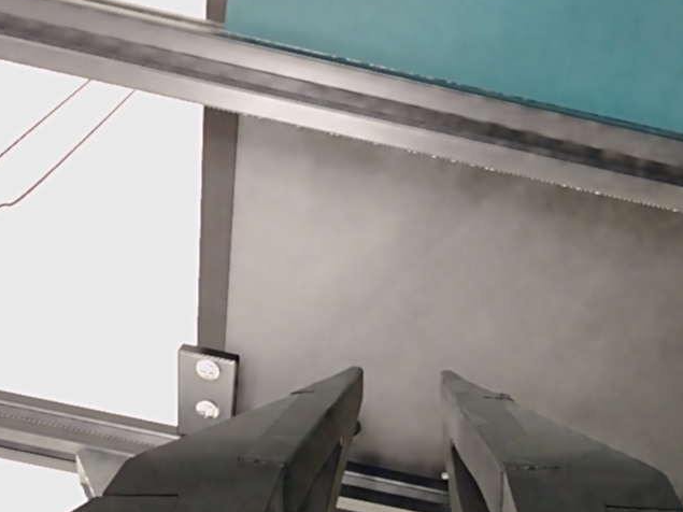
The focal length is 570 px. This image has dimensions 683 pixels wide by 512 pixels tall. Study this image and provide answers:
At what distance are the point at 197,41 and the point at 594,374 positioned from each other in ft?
0.588

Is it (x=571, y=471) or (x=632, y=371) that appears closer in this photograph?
(x=571, y=471)

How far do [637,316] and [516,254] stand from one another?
0.051 m

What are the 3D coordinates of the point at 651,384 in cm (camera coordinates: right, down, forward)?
(12.0, 5.0, 21.0)

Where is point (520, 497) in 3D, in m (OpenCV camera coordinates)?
(0.025, 0.034, 0.078)

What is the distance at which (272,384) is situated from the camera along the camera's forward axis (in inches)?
9.52

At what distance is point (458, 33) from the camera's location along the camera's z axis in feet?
0.527

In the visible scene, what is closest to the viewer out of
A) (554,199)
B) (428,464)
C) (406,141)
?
(406,141)

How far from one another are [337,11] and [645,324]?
15.0 cm

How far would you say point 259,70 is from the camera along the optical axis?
16.1 cm

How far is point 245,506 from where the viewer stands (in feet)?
0.262

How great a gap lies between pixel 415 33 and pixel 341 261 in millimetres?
83

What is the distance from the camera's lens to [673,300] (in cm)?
19.2

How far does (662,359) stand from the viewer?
0.204 meters

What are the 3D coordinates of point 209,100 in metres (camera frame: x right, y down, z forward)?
(-0.037, -0.044, 0.167)

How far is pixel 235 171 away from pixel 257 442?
0.121 meters

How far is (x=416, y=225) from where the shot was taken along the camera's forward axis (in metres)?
0.197

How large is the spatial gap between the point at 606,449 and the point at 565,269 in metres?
0.112

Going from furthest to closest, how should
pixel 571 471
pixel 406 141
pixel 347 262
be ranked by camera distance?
pixel 347 262 → pixel 406 141 → pixel 571 471

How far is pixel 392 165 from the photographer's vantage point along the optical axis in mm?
188

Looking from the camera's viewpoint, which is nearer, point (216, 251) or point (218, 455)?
point (218, 455)

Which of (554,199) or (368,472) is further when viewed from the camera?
(368,472)

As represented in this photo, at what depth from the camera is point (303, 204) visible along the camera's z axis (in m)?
0.201
